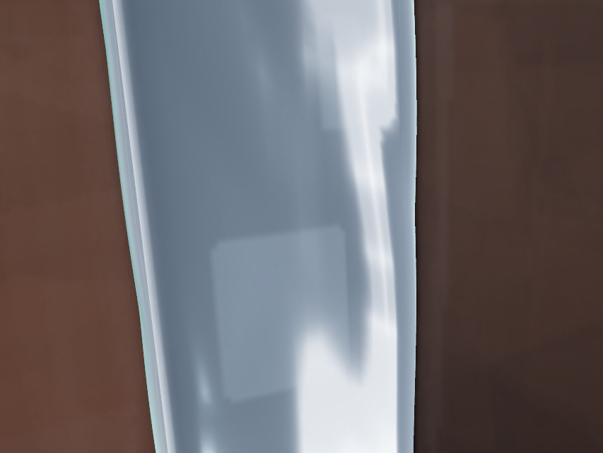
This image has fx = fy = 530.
Prompt: In this picture, how far from the camera is the surface at x=34, y=416? A rough figure will do.
Response: Roughly 11 cm from the viewpoint.

Prompt: Find out if the surface at x=510, y=416 is farther than 20 cm from the camera
Response: no

Prompt: Is the surface at x=461, y=221 nearer the camera than the surface at x=591, y=214 is?
Response: no

Prompt: Estimate how far from the lens the surface at x=521, y=123 is. A rough figure will do.
Response: About 8 cm.

Prompt: Estimate the distance between the camera and the surface at x=521, y=70. A rough figure will do.
Response: The depth is 8 cm.

